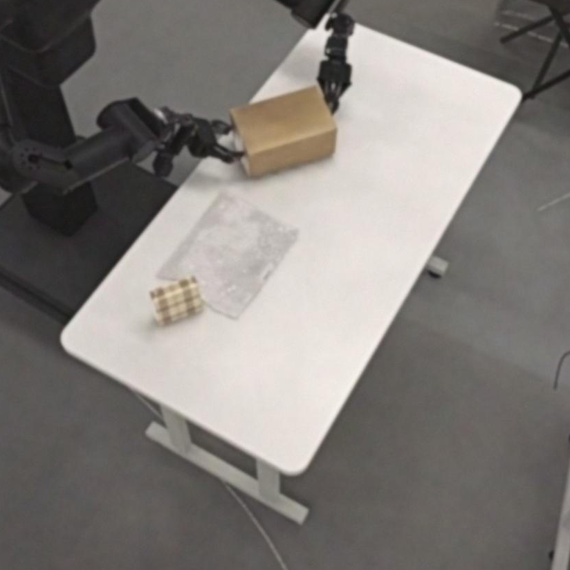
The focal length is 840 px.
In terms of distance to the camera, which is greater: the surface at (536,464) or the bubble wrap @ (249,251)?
That would be the surface at (536,464).
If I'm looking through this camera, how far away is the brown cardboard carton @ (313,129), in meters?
I'd say 1.96 m.
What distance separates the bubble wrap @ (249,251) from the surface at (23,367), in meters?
About 1.11 m.
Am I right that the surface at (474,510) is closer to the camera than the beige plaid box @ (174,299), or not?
Nope
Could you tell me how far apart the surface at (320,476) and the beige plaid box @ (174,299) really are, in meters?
I'd say 0.95 m.
